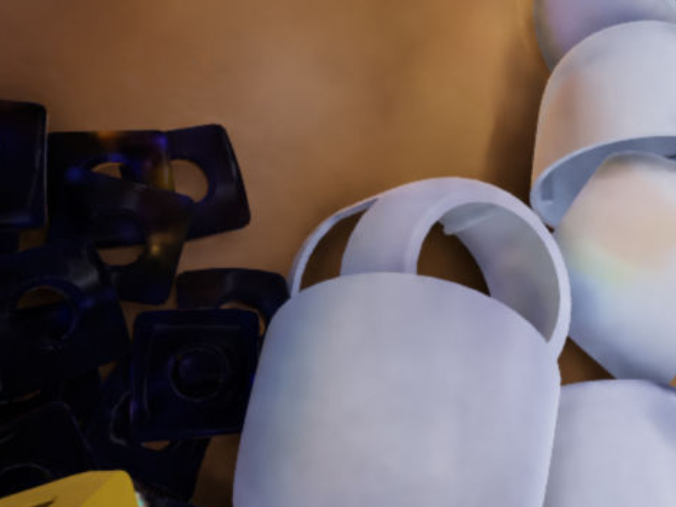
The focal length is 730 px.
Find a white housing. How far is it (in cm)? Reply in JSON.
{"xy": [456, 467], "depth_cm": 12.1}
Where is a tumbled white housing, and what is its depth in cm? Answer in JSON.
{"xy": [630, 257], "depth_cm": 18.2}
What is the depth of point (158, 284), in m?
0.166
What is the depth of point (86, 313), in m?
0.149
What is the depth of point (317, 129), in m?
0.203
